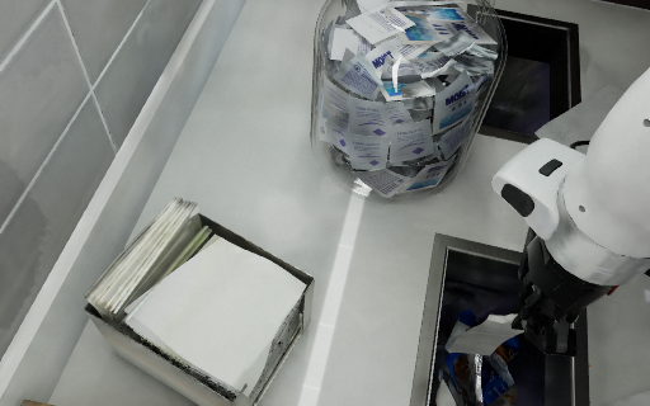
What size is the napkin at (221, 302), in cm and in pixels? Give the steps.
True span ≈ 11.9 cm
Endpoints: (187, 360), (252, 252)
Span in the image = √((252 - 187)² + (360 - 252)²) = 126 px
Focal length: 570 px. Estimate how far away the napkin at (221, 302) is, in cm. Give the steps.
Depth = focal length × true span / span in the image = 570 × 11.9 / 126 = 53.8 cm
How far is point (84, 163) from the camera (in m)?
0.568
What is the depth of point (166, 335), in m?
0.517
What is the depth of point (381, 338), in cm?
63.9
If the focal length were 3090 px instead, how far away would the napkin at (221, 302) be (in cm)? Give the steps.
Depth = focal length × true span / span in the image = 3090 × 11.9 / 126 = 291.8 cm
